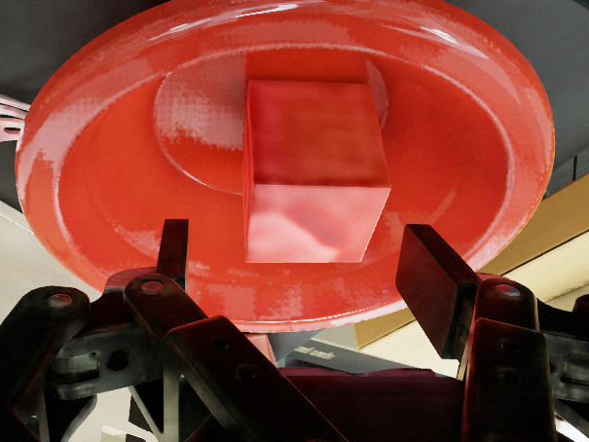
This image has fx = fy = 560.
- How far into the scene is the red block at (x=333, y=154), counting from the camera? (Unit: millimetres)
- 194 mm
- Estimate the camera's range to the point at (x=583, y=95). (Unit: millimetres)
- 234 mm
- Could you estimate how far the point at (x=353, y=425) is from the camera? (Unit: millimetres)
- 89 mm
